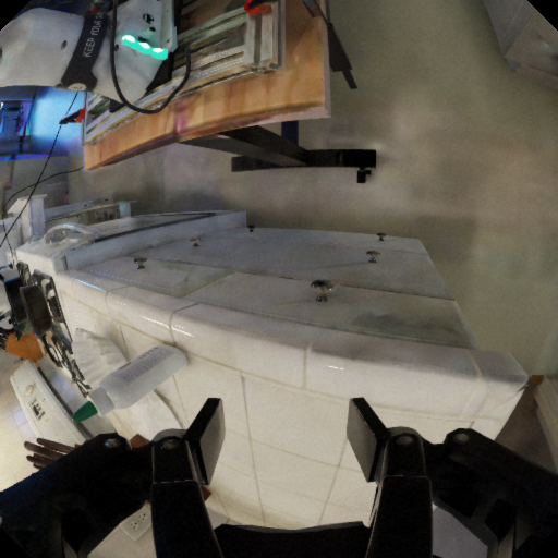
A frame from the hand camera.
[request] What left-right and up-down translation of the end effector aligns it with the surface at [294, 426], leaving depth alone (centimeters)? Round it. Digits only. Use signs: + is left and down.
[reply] -1, +9
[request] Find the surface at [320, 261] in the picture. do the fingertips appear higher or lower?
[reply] lower
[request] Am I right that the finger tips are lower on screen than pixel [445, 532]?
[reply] no
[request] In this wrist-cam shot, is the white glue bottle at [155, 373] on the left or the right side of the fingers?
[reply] left
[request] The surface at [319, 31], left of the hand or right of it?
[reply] right
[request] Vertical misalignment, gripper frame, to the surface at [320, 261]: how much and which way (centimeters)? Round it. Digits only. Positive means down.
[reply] -10
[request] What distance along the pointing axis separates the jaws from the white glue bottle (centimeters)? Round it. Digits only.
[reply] 12
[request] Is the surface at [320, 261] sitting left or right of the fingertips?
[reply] right
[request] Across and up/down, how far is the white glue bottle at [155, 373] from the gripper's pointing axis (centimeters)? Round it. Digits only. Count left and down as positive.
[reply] +13, +3
